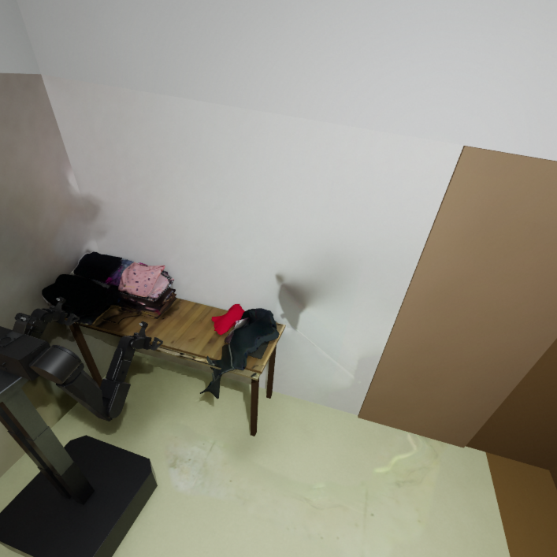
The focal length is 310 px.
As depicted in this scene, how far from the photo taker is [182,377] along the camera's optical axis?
9.162 ft

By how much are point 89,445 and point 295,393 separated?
5.001 feet

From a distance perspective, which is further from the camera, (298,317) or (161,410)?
(161,410)

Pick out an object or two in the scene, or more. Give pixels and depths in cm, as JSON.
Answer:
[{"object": "crumpled dark garment", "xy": [246, 339], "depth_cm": 192.9}, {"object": "pink printed garment", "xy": [137, 276], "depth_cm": 222.3}]

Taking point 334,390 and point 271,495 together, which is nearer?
point 271,495

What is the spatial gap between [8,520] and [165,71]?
2.48 m

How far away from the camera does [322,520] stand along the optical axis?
1.83m

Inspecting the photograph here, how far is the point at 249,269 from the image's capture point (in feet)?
7.05

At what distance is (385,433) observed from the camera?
2.38 metres

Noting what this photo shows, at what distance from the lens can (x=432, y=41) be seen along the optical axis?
1.33 m

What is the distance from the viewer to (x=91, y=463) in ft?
6.21

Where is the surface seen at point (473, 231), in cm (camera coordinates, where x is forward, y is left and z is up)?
(155.7, -101.3, 22.9)

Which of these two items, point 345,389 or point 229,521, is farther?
point 345,389

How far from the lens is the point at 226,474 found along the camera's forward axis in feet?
6.78

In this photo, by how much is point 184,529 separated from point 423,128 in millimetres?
2579

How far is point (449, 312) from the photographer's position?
179.8 centimetres

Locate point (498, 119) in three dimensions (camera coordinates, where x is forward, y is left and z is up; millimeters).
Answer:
(1354, -957, 669)

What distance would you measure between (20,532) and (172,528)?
0.76 meters
